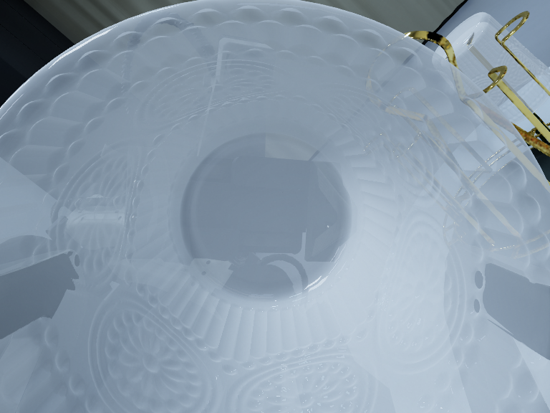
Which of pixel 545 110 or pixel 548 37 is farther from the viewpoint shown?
pixel 548 37

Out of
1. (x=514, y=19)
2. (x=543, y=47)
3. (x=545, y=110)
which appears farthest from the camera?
(x=543, y=47)

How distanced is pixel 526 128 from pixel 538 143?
0.685ft

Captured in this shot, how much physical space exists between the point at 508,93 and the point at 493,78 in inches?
0.69

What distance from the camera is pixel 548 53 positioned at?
1486 mm

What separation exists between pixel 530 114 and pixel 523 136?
0.043 meters

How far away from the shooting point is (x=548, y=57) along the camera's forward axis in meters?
1.468

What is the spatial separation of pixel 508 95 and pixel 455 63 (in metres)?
0.056

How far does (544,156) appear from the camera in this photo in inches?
18.97

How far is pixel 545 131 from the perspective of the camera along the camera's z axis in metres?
0.340

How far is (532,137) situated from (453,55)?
0.101 metres

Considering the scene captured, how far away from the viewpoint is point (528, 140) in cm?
37.3

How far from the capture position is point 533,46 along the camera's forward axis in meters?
1.619

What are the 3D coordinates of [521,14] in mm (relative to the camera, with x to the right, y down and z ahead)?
(204, -158, 352)

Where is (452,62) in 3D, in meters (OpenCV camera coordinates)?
(0.151, -0.122, 0.362)

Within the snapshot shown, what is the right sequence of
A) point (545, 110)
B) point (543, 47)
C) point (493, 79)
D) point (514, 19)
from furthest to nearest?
point (543, 47) > point (545, 110) > point (514, 19) > point (493, 79)

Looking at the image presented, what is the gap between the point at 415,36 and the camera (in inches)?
14.12

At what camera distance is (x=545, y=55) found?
58.89 inches

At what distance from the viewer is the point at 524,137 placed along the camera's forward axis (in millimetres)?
374

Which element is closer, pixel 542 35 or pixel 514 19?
pixel 514 19

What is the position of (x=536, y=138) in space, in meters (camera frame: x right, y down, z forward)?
(0.229, -0.059, 0.375)

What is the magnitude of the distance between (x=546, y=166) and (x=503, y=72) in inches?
8.65

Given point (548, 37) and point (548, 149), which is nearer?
point (548, 149)
